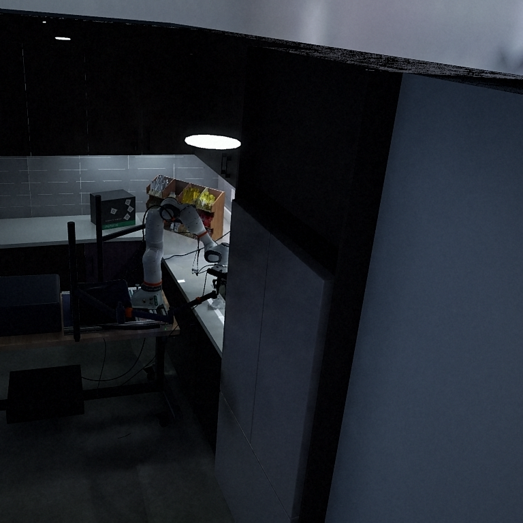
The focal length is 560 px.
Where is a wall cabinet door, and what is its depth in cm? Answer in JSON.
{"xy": [54, 129], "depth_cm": 421.1}
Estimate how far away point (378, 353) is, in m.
1.874
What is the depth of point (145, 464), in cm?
342.5
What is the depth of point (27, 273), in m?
4.329
